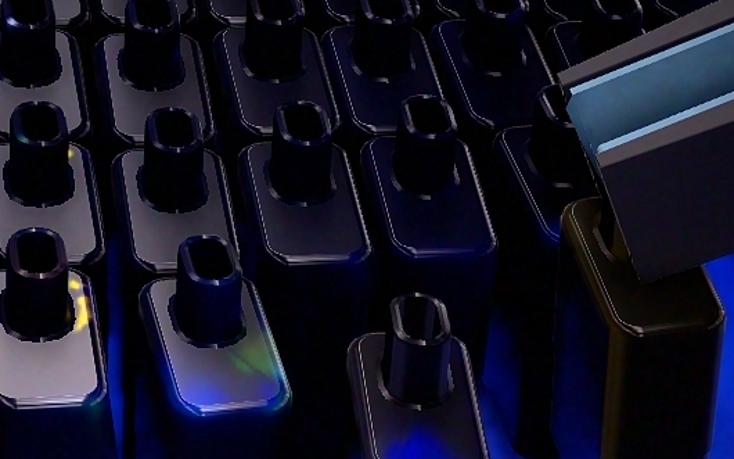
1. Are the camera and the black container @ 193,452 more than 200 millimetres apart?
Yes.
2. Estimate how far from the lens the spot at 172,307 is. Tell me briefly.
Estimated at 585 millimetres.
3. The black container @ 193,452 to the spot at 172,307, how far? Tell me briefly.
Looks like 33 millimetres.
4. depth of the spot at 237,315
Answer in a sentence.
It's roughly 578 millimetres from the lens.
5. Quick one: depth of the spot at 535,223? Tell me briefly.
Depth: 618 millimetres.
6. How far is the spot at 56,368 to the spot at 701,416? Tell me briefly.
Estimated: 123 millimetres.
